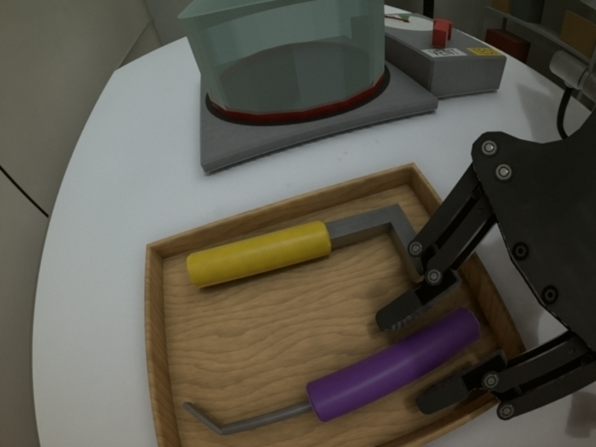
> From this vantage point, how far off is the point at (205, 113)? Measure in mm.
Around 210 millimeters.
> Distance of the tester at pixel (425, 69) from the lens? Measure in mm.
Around 180 millimeters.
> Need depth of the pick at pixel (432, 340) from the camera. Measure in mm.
Around 83 millimeters.
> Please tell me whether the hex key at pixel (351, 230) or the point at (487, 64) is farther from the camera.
The point at (487, 64).
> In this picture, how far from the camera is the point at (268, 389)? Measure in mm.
Around 96 millimeters.
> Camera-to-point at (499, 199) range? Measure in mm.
Around 68 millimeters.
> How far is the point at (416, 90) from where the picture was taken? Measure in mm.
Around 189 millimeters.
